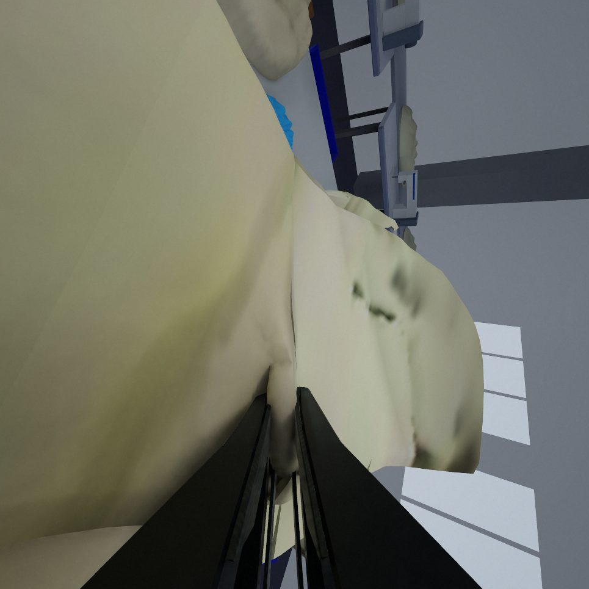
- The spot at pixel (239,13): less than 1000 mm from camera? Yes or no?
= Yes.
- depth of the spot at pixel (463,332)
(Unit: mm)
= 256
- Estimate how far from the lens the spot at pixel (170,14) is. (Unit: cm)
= 8.9
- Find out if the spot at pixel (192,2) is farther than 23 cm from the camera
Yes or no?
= No.
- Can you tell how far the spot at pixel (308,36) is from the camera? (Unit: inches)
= 31.0
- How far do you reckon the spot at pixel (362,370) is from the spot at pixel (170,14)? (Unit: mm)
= 180
